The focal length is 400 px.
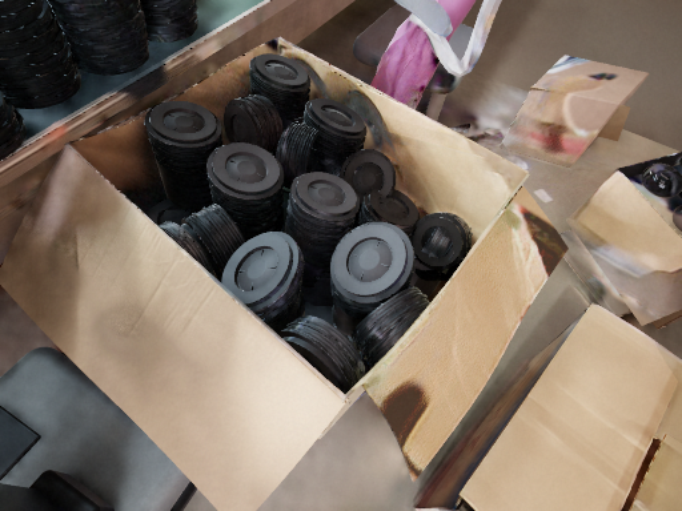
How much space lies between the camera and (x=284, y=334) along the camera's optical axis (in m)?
0.516

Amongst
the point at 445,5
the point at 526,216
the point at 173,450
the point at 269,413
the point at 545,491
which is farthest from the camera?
the point at 445,5

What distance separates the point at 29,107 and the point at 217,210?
320 mm

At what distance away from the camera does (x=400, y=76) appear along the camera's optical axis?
1127 mm

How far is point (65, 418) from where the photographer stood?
82.0 centimetres

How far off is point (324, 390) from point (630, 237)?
4.060 feet

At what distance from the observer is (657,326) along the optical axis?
4.163ft

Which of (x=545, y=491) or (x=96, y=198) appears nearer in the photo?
(x=96, y=198)

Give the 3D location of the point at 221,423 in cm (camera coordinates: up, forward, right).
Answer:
(-20.7, 49.2, -14.7)

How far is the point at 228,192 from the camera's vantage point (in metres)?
0.606

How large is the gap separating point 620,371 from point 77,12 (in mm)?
1177

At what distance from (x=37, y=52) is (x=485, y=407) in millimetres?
1225

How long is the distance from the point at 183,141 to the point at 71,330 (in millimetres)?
333

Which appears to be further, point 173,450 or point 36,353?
point 36,353

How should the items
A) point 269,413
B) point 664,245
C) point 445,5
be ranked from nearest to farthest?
point 269,413 → point 445,5 → point 664,245

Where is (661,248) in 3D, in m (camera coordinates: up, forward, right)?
(0.022, 1.184, 0.949)

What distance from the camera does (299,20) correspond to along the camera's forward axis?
1072 millimetres

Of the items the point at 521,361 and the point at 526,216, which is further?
the point at 521,361

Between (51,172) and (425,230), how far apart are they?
0.624m

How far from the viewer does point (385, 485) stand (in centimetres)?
98.6

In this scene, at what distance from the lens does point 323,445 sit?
102.1 cm

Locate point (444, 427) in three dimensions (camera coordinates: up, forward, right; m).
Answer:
(-0.238, 0.552, 0.142)

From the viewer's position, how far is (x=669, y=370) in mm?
871
